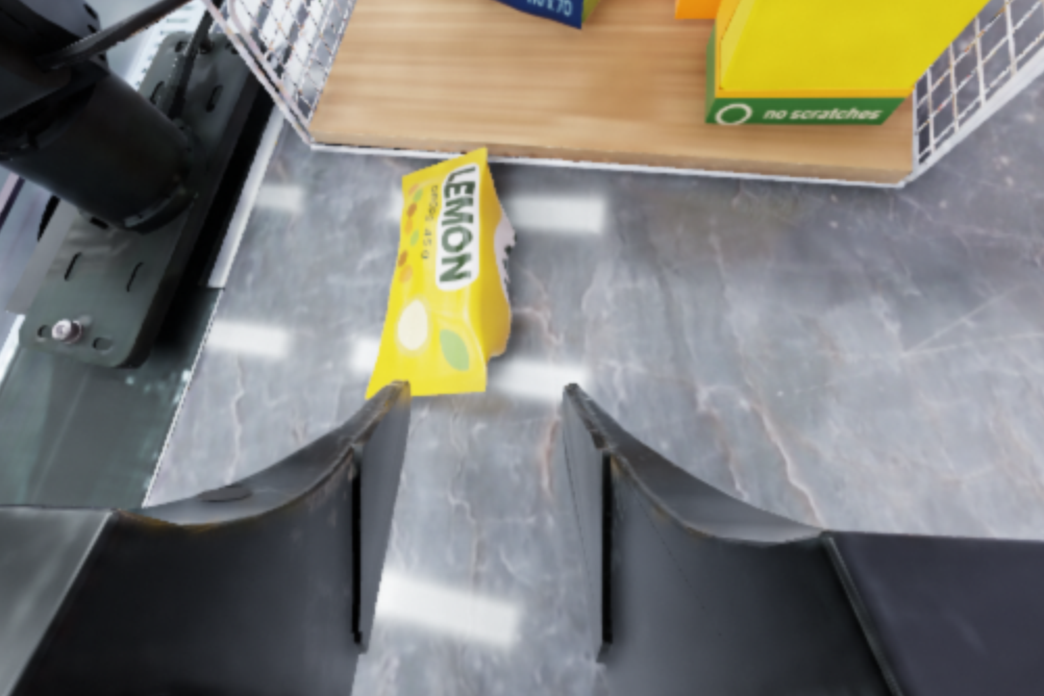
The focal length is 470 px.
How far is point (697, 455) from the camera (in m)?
0.190
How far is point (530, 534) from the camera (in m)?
0.191
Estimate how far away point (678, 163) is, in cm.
22.2
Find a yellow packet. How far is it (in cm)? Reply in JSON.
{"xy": [449, 228], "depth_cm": 20.4}
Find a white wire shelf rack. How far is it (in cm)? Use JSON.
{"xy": [611, 109], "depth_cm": 23.0}
